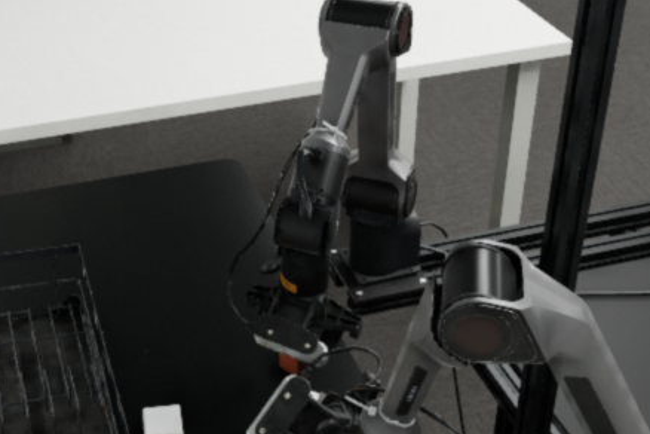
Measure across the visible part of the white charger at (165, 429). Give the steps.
True span ≈ 4.6 cm
Edges: (144, 432), (182, 428)
Span in pixels = √((182 − 144)² + (432 − 428)²) = 38 px
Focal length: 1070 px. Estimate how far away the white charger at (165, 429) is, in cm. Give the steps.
Distance from the camera = focal length × true span ÷ span in pixels = 1070 × 4.6 ÷ 38 = 129.5 cm
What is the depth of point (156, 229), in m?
1.702
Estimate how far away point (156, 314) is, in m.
1.521
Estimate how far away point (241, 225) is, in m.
1.703
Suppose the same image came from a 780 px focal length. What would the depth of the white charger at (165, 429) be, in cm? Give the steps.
Distance from the camera = focal length × true span ÷ span in pixels = 780 × 4.6 ÷ 38 = 94.4 cm
